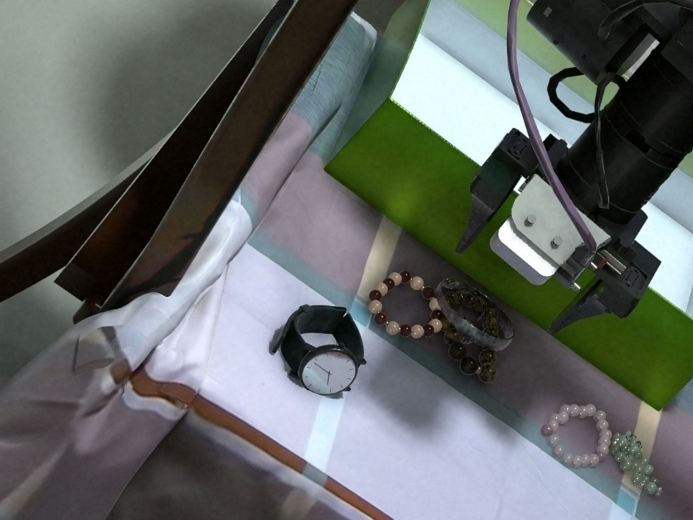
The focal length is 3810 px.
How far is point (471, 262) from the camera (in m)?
2.461
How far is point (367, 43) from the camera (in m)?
2.553
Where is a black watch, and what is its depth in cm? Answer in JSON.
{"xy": [326, 371], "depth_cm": 228.0}
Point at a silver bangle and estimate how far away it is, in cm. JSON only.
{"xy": [484, 339], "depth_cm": 240.3}
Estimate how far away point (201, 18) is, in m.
3.215
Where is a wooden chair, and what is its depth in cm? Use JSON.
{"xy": [121, 226], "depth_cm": 229.2}
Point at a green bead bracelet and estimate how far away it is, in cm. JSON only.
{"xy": [636, 478], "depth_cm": 242.7}
